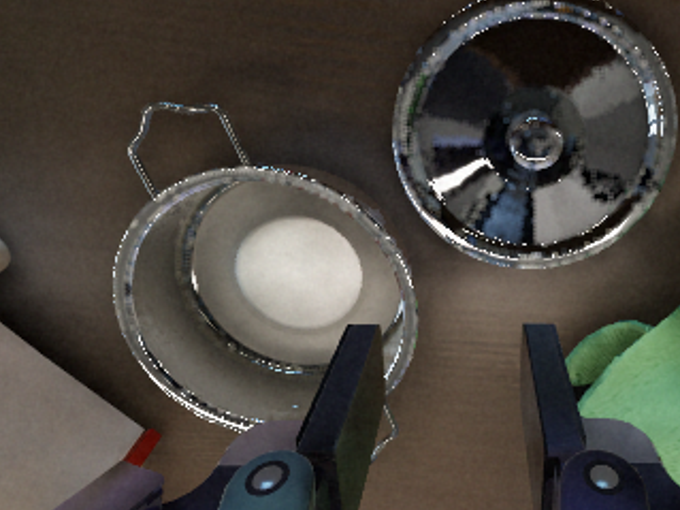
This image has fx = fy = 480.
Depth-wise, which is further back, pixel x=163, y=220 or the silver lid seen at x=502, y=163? pixel x=163, y=220
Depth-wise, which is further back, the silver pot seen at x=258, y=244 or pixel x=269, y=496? the silver pot seen at x=258, y=244
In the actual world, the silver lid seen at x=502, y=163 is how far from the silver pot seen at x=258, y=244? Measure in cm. 9.7 centimetres
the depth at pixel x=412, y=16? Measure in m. 0.148 metres
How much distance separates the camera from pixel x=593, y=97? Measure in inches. 5.4 inches
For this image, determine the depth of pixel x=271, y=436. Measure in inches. 3.6 inches
